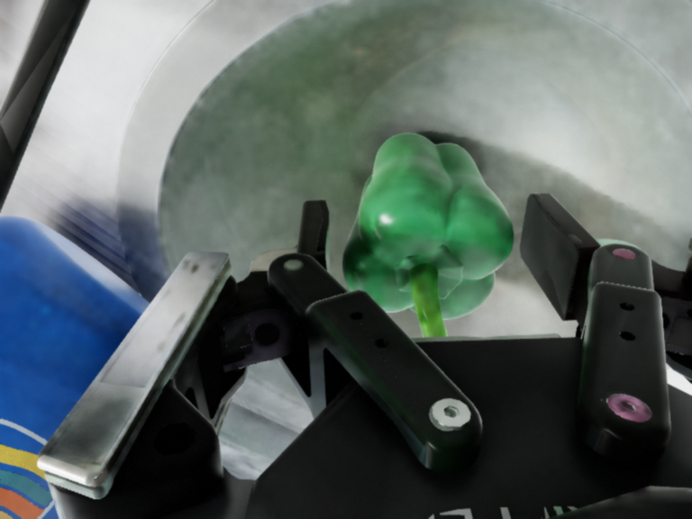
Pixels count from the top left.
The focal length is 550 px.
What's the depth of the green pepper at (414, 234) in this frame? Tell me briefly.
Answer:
It's roughly 0.142 metres from the lens.
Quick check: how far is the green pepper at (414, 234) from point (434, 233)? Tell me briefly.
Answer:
That's roughly 0.005 metres.
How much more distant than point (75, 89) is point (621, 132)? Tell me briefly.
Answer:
Point (621, 132) sits 0.024 metres further back.
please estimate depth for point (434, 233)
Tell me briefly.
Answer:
Roughly 0.142 metres.
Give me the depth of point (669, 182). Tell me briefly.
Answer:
Approximately 0.145 metres.
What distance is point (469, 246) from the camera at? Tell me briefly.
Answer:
Roughly 0.143 metres.
